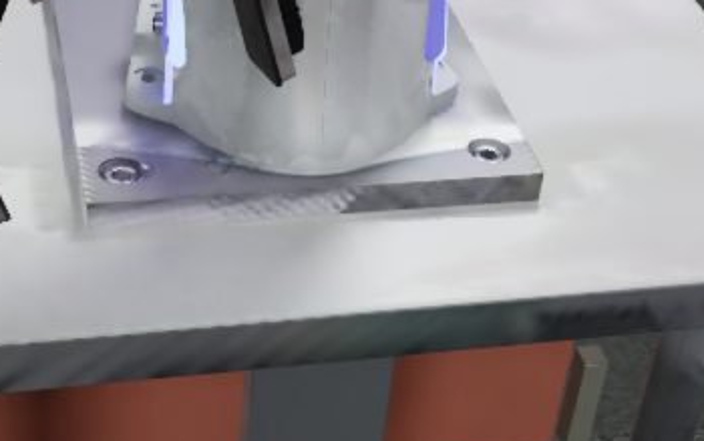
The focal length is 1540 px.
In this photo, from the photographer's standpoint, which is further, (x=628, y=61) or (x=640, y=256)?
(x=628, y=61)

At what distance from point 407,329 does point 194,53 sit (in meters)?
0.18

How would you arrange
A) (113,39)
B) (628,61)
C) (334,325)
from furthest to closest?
(628,61) > (113,39) > (334,325)

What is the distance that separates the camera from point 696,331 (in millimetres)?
816

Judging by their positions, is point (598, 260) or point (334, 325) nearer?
point (334, 325)

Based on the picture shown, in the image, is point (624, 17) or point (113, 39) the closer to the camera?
point (113, 39)

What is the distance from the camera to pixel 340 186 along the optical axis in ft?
2.60

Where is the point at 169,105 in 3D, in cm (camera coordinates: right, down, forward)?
(-9.7, -6.1, 81.5)

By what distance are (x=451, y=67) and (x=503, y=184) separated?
110 mm

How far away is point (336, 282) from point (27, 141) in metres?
0.20

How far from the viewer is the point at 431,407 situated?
107.8cm

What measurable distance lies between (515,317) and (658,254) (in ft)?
0.29

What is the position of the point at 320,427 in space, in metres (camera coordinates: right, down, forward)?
(-0.017, 0.115, 0.855)

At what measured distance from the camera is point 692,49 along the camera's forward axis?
97.7 cm

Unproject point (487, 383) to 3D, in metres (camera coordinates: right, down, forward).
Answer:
(0.095, 0.113, 1.076)

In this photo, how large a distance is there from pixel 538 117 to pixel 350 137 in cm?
14.6

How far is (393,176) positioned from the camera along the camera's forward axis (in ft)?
2.64

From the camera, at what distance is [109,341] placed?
0.72 m

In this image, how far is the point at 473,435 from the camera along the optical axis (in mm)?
1106

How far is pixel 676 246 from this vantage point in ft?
2.65

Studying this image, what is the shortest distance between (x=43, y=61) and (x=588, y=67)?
0.33m

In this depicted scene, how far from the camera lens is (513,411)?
1.10 m

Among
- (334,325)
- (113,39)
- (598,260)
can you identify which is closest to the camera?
(334,325)
